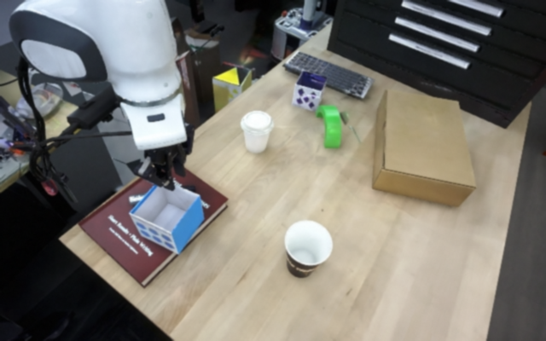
viewer distance to pixel [164, 44] ... 364 mm
viewer distance to the brown cardboard box at [420, 141] ... 801 mm
viewer distance to the paper cup at [304, 243] ... 662 mm
viewer distance to pixel [106, 77] ... 376 mm
viewer distance to pixel [429, 259] ... 692 mm
viewer distance to pixel [288, 217] ... 735 mm
